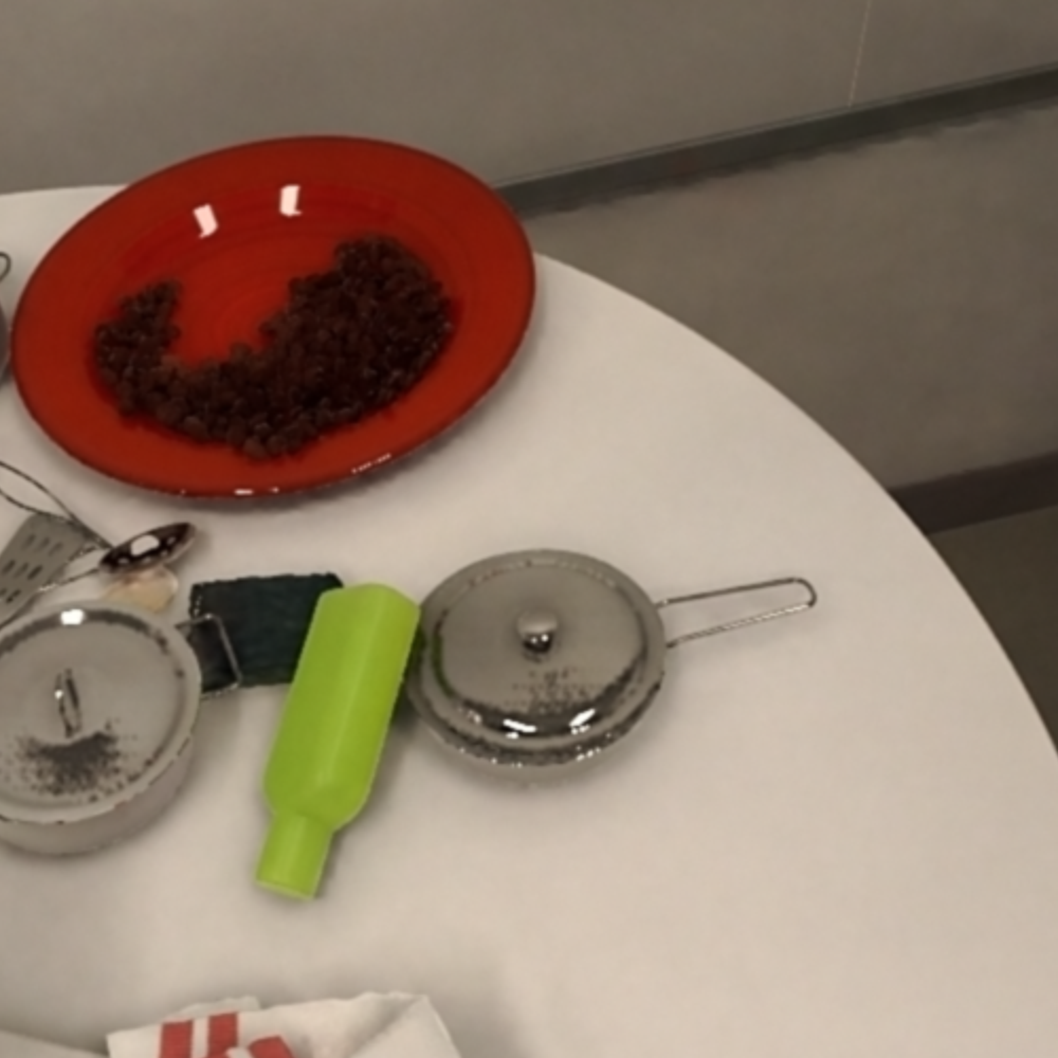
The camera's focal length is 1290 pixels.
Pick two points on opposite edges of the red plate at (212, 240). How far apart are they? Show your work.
True size: about 25.8 cm
Edges: (14, 382), (533, 252)
Size in pixels = sqrt((533 - 14)^2 + (382 - 252)^2) = 535 px
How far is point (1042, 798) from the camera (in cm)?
46.9
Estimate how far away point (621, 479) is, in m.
0.57
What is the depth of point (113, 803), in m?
0.46
